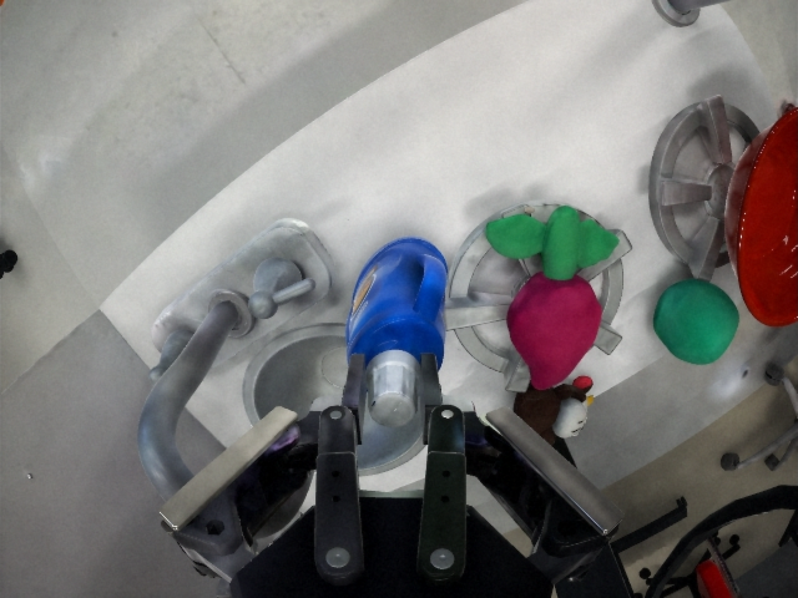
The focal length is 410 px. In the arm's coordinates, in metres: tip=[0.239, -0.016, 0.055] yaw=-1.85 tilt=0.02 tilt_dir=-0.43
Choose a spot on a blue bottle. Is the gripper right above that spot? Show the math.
Blue bottle: pixel (395, 319)
Spot straight below the gripper: (394, 285)
Offset right in the image ≈ 0.002 m
Offset up in the image ≈ 0.023 m, ignoring height (the point only appears below the landing spot because of the viewpoint)
Image right, in the arm's axes = (cos(yaw), sin(yaw)) = (cos(-1.85), sin(-1.85)) = (-0.276, -0.961)
Image up, in the arm's axes = (-sin(yaw), cos(yaw)) = (0.961, -0.276)
Move = offset right × image right + offset up × image up = 0.002 × (-0.276, -0.961) + 0.023 × (0.961, -0.276) = (0.022, -0.008) m
New position = tip + move = (0.239, -0.016) + (0.022, -0.008) = (0.261, -0.024) m
Length of the move = √(0.022² + (-0.008)²) = 0.023 m
Lined up (within 0.02 m)? 0.023 ≥ 0.02, so no
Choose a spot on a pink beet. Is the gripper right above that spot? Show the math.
Pink beet: pixel (546, 335)
Spot straight below the gripper: (394, 285)
Offset right in the image ≈ 0.089 m
Offset up in the image ≈ -0.008 m
Image right, in the arm's axes = (cos(yaw), sin(yaw)) = (cos(-1.85), sin(-1.85)) = (-0.276, -0.961)
Image up, in the arm's axes = (-sin(yaw), cos(yaw)) = (0.961, -0.276)
Move = offset right × image right + offset up × image up = 0.089 × (-0.276, -0.961) + (-0.008) × (0.961, -0.276) = (-0.032, -0.083) m
New position = tip + move = (0.239, -0.016) + (-0.032, -0.083) = (0.207, -0.099) m
Length of the move = √((-0.032)² + (-0.083)²) = 0.089 m
Lined up (within 0.02 m)? 0.089 ≥ 0.02, so no
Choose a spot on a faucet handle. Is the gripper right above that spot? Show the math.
Faucet handle: pixel (273, 279)
Spot straight below the gripper: (394, 285)
Offset right in the image ≈ -0.068 m
Offset up in the image ≈ 0.023 m
Image right, in the arm's axes = (cos(yaw), sin(yaw)) = (cos(-1.85), sin(-1.85)) = (-0.276, -0.961)
Image up, in the arm's axes = (-sin(yaw), cos(yaw)) = (0.961, -0.276)
Move = offset right × image right + offset up × image up = -0.068 × (-0.276, -0.961) + 0.023 × (0.961, -0.276) = (0.041, 0.059) m
New position = tip + move = (0.239, -0.016) + (0.041, 0.059) = (0.280, 0.043) m
Length of the move = √(0.041² + 0.059²) = 0.072 m
Lined up (within 0.02 m)? 0.072 ≥ 0.02, so no
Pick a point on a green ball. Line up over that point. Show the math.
Green ball: pixel (703, 335)
Spot straight below the gripper: (394, 285)
Offset right in the image ≈ 0.224 m
Offset up in the image ≈ -0.018 m
Image right, in the arm's axes = (cos(yaw), sin(yaw)) = (cos(-1.85), sin(-1.85)) = (-0.276, -0.961)
Image up, in the arm's axes = (-sin(yaw), cos(yaw)) = (0.961, -0.276)
Move = offset right × image right + offset up × image up = 0.224 × (-0.276, -0.961) + (-0.018) × (0.961, -0.276) = (-0.079, -0.210) m
New position = tip + move = (0.239, -0.016) + (-0.079, -0.210) = (0.160, -0.226) m
Length of the move = √((-0.079)² + (-0.210)²) = 0.224 m
Lined up to begin with (within 0.02 m)? 0.224 ≥ 0.02, so no
